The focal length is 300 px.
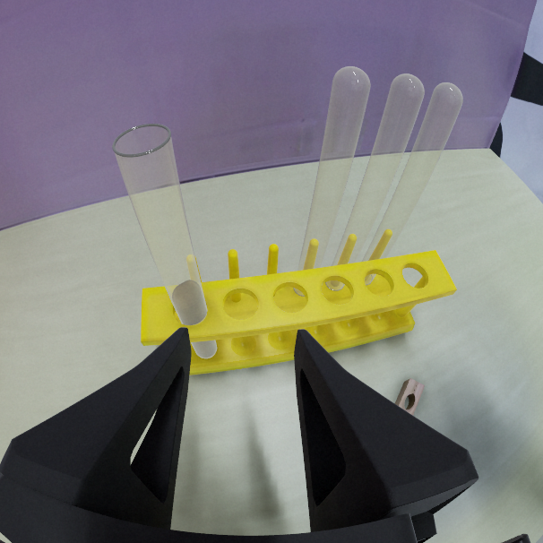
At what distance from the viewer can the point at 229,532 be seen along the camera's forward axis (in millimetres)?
170

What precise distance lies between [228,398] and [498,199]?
532mm

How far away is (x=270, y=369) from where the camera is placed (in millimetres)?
252

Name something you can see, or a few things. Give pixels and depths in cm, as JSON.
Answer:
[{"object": "clear empty test tube", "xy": [339, 164], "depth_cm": 15.2}, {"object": "wooden test tube holder", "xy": [409, 385], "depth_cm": 23.5}]

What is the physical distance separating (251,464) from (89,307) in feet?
0.723

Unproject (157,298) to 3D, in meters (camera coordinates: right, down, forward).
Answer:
(-0.074, 0.019, 0.184)

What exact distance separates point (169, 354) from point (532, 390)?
1.280ft

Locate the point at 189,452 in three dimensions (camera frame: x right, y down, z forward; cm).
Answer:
(-6.4, 15.1, 20.7)

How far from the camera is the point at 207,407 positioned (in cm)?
23.0

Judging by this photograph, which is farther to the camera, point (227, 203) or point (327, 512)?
point (227, 203)

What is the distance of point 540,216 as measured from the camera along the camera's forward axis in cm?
40.3

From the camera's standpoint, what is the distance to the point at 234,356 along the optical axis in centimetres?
24.2

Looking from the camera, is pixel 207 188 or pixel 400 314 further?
pixel 207 188

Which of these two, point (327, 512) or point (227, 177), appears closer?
point (327, 512)

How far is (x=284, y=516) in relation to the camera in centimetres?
18.1

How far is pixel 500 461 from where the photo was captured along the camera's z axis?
19.5 cm

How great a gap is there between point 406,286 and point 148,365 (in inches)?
7.15

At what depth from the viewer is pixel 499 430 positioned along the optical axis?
0.702 ft
